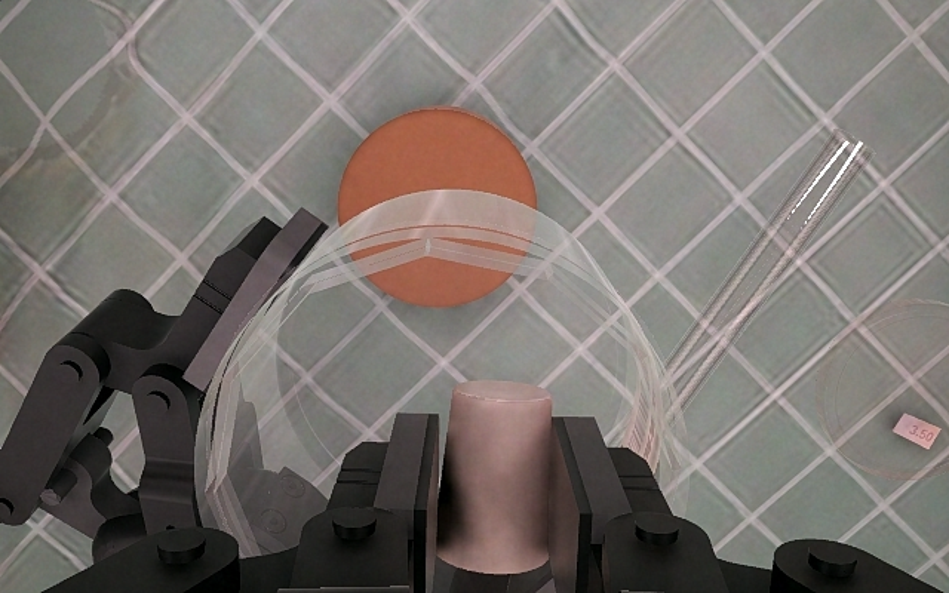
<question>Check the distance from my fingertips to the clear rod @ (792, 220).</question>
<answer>About 28.3 cm from the clear rod.</answer>
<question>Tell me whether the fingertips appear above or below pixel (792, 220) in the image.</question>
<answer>In the image, the fingertips are below pixel (792, 220).</answer>
